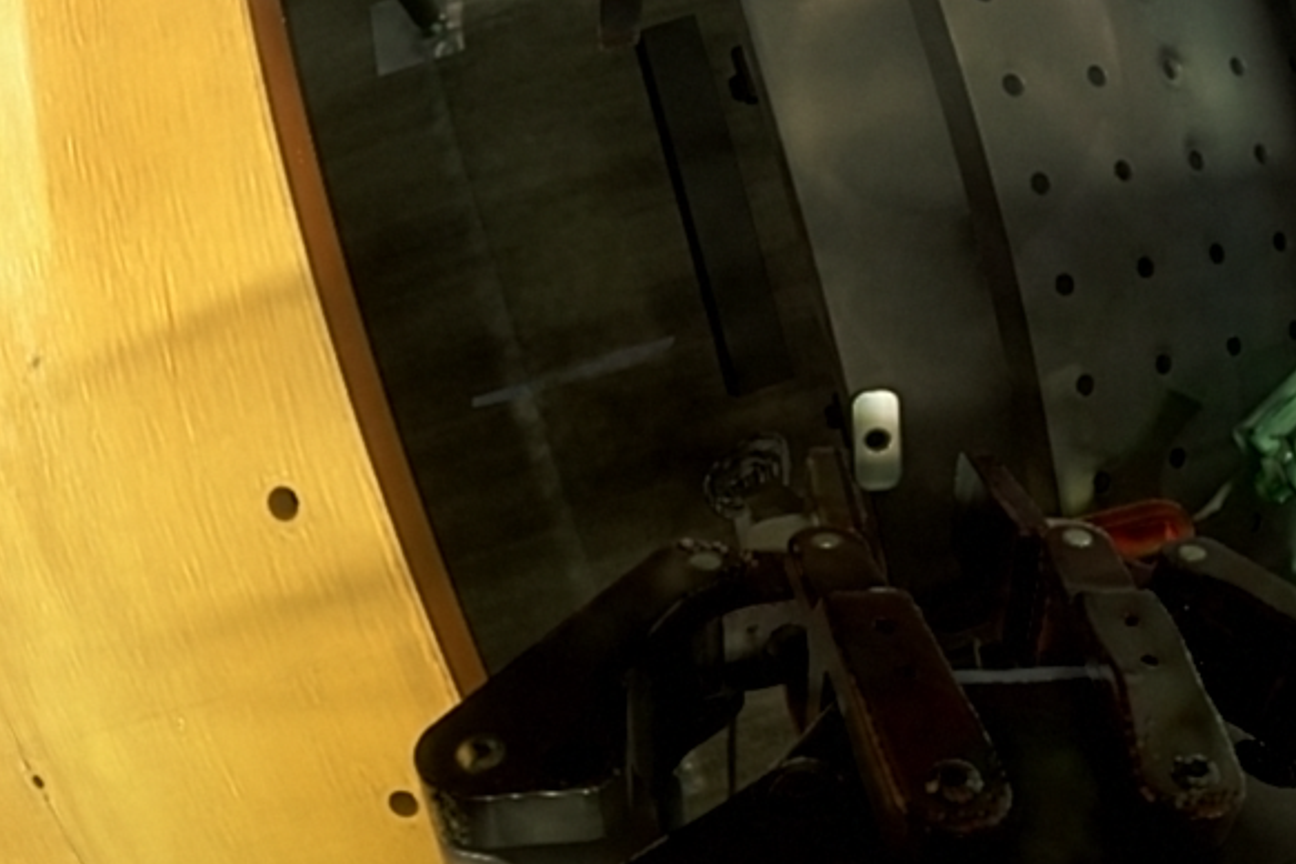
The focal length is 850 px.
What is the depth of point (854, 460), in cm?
20.4
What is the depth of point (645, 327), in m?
1.023
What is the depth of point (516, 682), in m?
0.093
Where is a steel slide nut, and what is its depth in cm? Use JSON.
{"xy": [865, 412], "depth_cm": 20.2}
